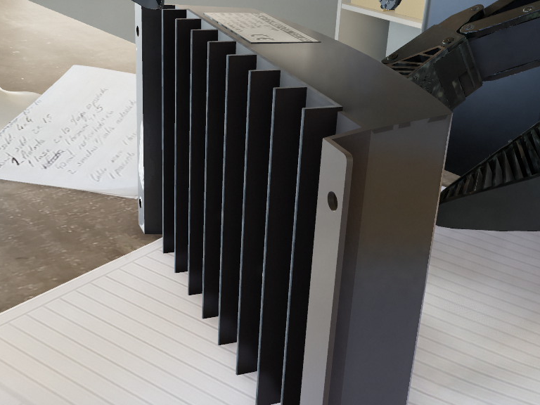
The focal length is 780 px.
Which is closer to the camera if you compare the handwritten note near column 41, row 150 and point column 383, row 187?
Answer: Point column 383, row 187.
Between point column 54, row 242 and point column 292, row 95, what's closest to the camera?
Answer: Point column 292, row 95.
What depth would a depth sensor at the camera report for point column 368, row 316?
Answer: About 0.216 metres.
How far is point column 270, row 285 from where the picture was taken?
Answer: About 0.238 metres.
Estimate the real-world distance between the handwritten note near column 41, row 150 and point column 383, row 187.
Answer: About 0.297 metres.
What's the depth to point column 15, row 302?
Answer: About 0.311 metres.
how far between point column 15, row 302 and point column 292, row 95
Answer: About 0.160 metres.
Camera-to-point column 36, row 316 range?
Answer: About 0.299 metres.
